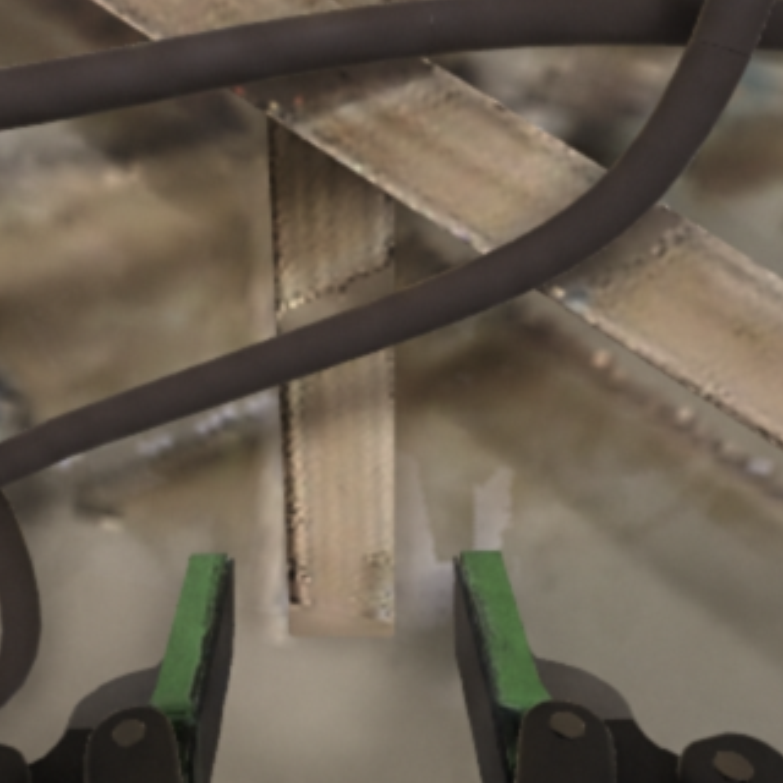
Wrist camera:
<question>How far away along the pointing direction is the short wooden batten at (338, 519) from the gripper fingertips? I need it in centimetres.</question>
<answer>0.7cm</answer>
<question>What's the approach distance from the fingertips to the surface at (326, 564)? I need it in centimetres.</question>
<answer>0.7cm</answer>
